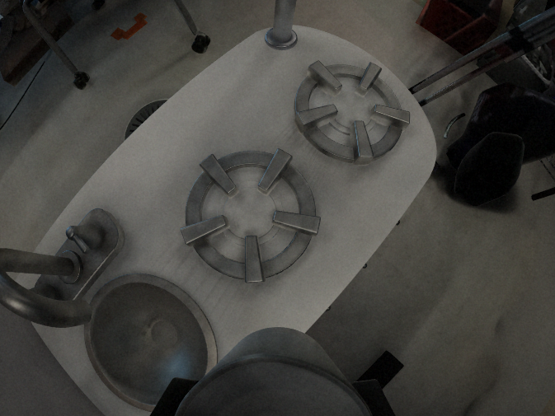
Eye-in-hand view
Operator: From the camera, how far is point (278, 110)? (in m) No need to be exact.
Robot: About 0.32 m.
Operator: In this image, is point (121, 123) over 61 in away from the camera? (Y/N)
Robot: N.
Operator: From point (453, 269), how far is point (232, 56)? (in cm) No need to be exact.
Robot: About 80 cm.
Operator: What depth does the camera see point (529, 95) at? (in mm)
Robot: About 417 mm.
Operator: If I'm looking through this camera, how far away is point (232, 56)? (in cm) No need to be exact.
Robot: About 34 cm.
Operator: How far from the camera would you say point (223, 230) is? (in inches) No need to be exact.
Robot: About 11 in.
